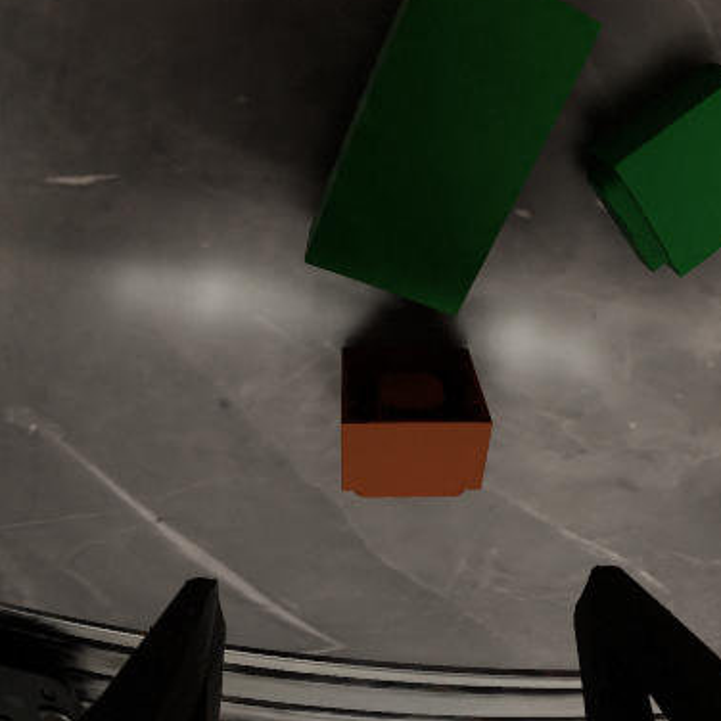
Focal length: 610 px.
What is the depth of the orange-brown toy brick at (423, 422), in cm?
12.5
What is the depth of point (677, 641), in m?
0.073
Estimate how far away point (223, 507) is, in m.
0.184
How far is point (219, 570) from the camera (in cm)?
20.3
